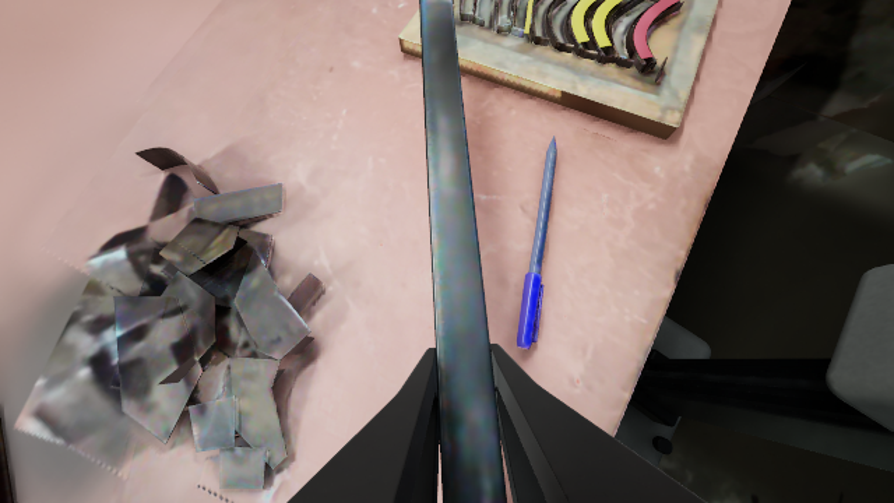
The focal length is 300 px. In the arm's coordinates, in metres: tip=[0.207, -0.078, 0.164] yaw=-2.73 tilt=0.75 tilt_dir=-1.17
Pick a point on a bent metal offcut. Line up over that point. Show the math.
Bent metal offcut: pixel (164, 155)
Spot straight below the gripper: (461, 358)
Gap right in the image ≈ -0.206 m
Gap up in the image ≈ 0.154 m
Image right, in the arm's axes = (cos(yaw), sin(yaw)) = (cos(-2.73), sin(-2.73)) = (-0.916, -0.400)
Image up, in the arm's axes = (-sin(yaw), cos(yaw)) = (0.400, -0.916)
Move = gap right * image right + gap up * image up = -0.206 * (-0.916, -0.400) + 0.154 * (0.400, -0.916) = (0.250, -0.059) m
Goal = tip + move = (0.207, -0.078) + (0.250, -0.059) = (0.457, -0.137) m
Length of the move = sqrt(0.250^2 + (-0.059)^2) = 0.257 m
Lined up to begin with (within 0.02 m)? 0.257 >= 0.02, so no
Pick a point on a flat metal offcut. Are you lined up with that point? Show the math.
Flat metal offcut: pixel (250, 470)
Spot straight below the gripper: (461, 358)
Gap right in the image ≈ -0.114 m
Gap up in the image ≈ -0.046 m
Image right, in the arm's axes = (cos(yaw), sin(yaw)) = (cos(-2.73), sin(-2.73)) = (-0.916, -0.400)
Image up, in the arm's axes = (-sin(yaw), cos(yaw)) = (0.400, -0.916)
Move = gap right * image right + gap up * image up = -0.114 * (-0.916, -0.400) + (-0.046) * (0.400, -0.916) = (0.086, 0.088) m
Goal = tip + move = (0.207, -0.078) + (0.086, 0.088) = (0.293, 0.010) m
Length of the move = sqrt(0.086^2 + 0.088^2) = 0.123 m
Lined up (within 0.02 m)? 0.123 >= 0.02, so no
